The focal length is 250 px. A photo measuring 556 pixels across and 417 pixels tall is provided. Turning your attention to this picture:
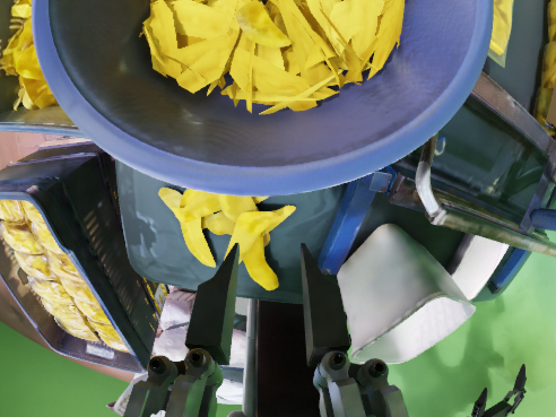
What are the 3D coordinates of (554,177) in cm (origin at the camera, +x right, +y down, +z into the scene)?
(31.8, -3.6, 16.0)

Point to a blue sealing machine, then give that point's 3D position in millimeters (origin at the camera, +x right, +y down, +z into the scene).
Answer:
[540,216], at (303, 8, 175)

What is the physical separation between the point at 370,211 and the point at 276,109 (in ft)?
0.632

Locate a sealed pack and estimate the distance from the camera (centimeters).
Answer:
(76, 319), 51.1 centimeters

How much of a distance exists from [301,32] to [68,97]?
142 mm

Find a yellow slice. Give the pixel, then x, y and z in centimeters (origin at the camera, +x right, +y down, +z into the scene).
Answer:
(249, 234), at (-3.2, 2.9, 28.1)

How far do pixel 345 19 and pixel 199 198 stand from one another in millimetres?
222

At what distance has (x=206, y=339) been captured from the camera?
74mm

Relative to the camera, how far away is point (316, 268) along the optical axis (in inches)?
4.10

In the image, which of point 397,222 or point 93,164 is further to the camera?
point 93,164

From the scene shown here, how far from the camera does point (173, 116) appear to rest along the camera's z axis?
0.132m

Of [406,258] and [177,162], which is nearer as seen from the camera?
[177,162]

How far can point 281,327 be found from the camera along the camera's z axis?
24.68 inches

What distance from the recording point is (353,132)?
130 millimetres

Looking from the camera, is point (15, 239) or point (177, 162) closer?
point (177, 162)

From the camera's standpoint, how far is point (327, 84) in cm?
15.8

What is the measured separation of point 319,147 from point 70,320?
0.820m

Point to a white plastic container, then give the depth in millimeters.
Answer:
(422, 301), 193 millimeters

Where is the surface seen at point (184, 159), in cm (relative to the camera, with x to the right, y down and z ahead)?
(-4.4, -2.3, 11.1)

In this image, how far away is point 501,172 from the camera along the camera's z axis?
10.69 inches

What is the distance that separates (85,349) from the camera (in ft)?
1.802
